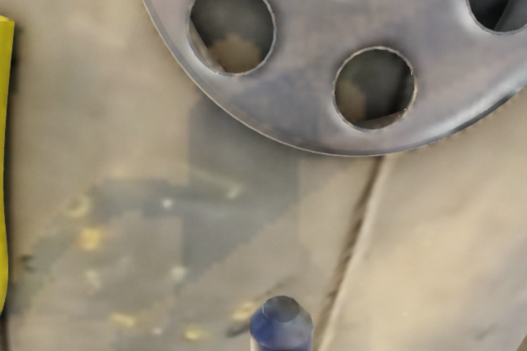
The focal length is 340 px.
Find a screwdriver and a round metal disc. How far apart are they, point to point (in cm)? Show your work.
Screwdriver: pixel (283, 318), depth ≈ 7.0 cm
Round metal disc: pixel (436, 5), depth ≈ 7.1 cm
Difference across the image ≈ 7.2 cm
Depth difference = 7.1 - 7.0 = 0.1 cm
Distance = sqrt(difference across the image^2 + depth difference^2) = sqrt(7.2^2 + 0.1^2) = 7.2 cm
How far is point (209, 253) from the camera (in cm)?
12.8
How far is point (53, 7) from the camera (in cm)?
9.7
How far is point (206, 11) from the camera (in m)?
0.10
